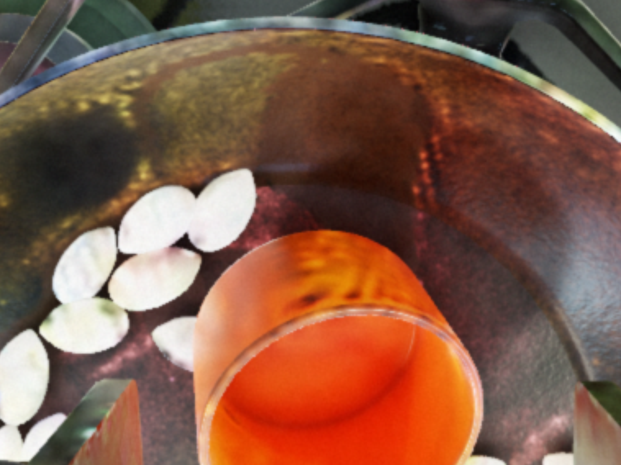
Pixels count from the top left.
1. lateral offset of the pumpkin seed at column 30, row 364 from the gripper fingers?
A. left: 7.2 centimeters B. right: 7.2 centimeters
A. left: 7.2 centimeters
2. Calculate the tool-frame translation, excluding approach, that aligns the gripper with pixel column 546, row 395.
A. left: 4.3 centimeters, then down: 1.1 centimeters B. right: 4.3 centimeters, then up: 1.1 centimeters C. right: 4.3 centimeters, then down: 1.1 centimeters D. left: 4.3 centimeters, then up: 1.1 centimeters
C. right: 4.3 centimeters, then down: 1.1 centimeters
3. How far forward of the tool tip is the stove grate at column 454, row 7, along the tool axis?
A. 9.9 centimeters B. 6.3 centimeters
B. 6.3 centimeters
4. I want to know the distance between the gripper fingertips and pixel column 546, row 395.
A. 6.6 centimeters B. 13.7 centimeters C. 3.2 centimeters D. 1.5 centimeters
A. 6.6 centimeters
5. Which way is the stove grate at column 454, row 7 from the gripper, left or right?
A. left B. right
B. right
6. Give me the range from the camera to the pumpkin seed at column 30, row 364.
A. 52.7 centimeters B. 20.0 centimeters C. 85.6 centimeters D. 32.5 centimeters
B. 20.0 centimeters
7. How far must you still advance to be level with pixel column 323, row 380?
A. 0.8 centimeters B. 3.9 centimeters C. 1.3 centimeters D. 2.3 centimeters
B. 3.9 centimeters
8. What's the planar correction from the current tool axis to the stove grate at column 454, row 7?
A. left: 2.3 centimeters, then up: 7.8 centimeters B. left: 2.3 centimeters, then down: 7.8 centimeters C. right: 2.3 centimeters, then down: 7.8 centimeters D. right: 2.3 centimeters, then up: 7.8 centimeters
D. right: 2.3 centimeters, then up: 7.8 centimeters
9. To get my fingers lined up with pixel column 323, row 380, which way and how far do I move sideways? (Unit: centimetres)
Left: 0.7 centimeters
